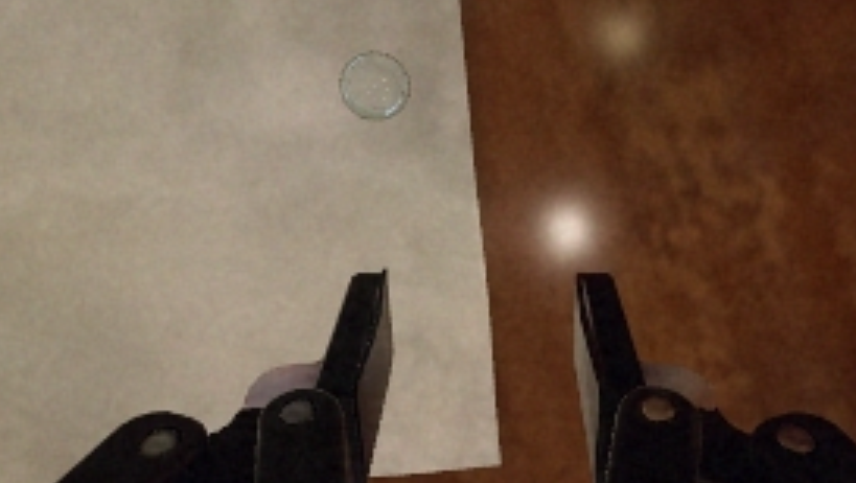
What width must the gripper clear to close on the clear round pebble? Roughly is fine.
2 cm
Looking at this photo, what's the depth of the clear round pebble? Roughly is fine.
19 cm
